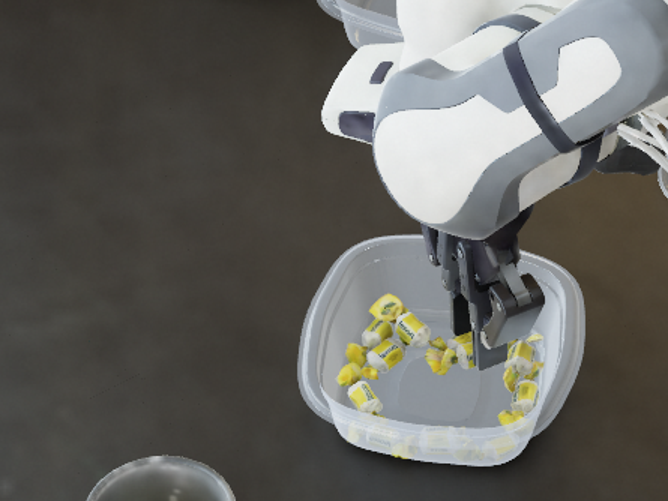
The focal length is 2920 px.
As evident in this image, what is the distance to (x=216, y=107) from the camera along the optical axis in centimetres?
208.3

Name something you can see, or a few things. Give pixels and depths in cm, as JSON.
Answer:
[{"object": "sweet", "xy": [379, 327], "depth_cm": 189.9}, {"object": "yellow candy", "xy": [517, 369], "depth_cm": 187.4}]

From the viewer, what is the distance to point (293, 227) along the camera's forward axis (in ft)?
6.54

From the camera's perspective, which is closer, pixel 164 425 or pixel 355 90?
pixel 355 90

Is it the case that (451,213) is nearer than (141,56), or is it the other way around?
(451,213)

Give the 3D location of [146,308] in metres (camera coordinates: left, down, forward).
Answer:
(0.125, 0.039, 1.946)

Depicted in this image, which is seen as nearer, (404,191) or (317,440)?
(404,191)

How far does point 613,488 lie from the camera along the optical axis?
181.6 cm

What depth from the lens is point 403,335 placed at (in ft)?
6.21

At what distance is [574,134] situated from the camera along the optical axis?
1.47m

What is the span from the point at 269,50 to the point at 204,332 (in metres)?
0.28

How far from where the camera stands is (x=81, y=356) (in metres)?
1.92

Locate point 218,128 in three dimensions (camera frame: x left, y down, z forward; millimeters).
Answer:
(82, -87, 2068)

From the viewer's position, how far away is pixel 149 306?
194.7cm

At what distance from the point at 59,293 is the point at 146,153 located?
0.14 metres

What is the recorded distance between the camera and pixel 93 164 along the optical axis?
2.05 meters

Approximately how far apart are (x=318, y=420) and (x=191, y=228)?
7.86 inches

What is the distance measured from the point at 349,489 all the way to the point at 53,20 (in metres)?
0.51
